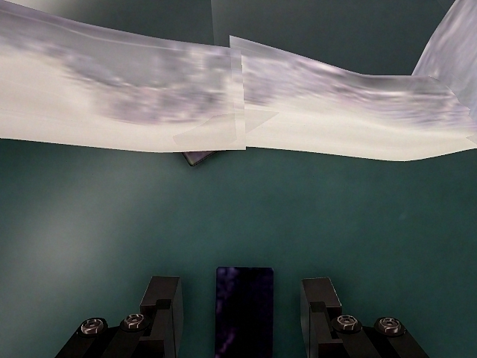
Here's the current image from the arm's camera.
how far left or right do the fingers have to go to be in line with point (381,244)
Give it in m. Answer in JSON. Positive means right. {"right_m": 0.043}
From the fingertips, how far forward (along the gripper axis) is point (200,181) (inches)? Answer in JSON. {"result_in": 0.7}
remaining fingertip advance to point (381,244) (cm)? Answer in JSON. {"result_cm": 1.1}
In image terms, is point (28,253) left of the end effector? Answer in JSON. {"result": true}
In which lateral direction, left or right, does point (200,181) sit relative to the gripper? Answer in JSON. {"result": "left"}
